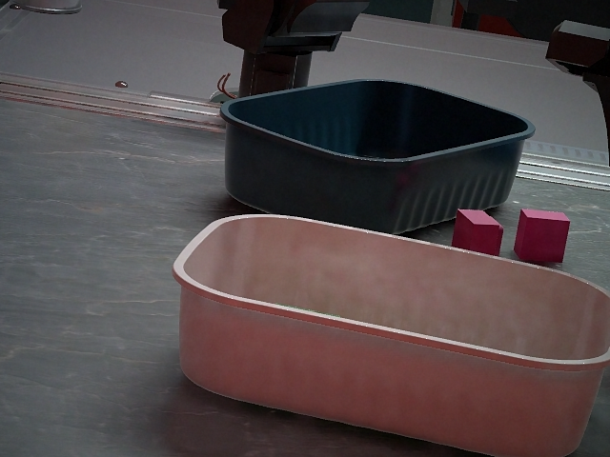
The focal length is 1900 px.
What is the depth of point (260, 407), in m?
1.029
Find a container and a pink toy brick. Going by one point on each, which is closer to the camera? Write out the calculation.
Container: pixel (419, 314), depth ≈ 113.3 cm
Pink toy brick: pixel (534, 233), depth ≈ 134.3 cm
Compare the depths: 113.3 < 134.3
Closer to the camera: container
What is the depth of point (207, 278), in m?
1.104
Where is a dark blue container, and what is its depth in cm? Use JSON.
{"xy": [460, 149], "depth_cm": 135.0}
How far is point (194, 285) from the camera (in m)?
1.004
